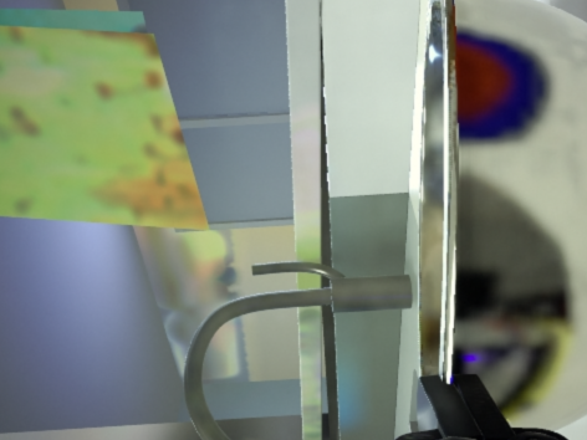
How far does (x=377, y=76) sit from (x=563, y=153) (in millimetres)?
592

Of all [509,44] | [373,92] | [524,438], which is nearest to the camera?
[524,438]

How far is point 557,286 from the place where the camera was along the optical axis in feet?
0.515

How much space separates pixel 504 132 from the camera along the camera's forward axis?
0.156 m

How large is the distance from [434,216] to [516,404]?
162mm

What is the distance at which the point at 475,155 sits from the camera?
0.505ft

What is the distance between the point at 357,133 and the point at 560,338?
631 mm

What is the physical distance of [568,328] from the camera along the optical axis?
0.530ft

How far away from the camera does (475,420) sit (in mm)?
132

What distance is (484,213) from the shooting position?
0.502ft

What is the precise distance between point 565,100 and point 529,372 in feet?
0.245

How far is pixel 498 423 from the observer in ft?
0.429

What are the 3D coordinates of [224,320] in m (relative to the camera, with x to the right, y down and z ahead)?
(-0.092, 0.135, 0.827)

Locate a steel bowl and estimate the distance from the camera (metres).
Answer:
(571, 281), 0.157 metres

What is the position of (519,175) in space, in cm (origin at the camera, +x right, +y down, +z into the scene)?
(5.8, -1.1, 15.4)

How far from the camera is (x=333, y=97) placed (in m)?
0.744

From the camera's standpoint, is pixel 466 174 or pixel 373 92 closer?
pixel 466 174

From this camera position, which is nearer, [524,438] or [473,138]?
[524,438]
